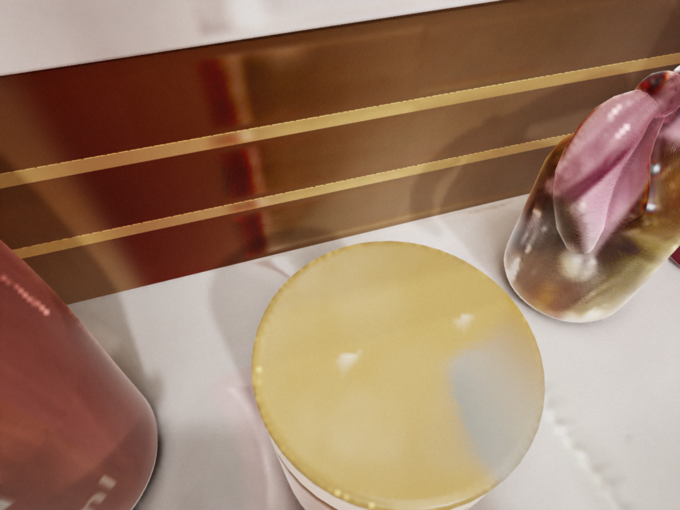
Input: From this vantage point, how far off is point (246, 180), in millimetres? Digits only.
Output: 190
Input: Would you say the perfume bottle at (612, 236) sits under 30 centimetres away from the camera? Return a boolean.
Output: true
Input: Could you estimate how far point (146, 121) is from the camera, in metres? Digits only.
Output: 0.157
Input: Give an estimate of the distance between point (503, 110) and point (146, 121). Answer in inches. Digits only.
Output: 6.1
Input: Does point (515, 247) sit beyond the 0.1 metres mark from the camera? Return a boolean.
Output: true
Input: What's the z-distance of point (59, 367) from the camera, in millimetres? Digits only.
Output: 105
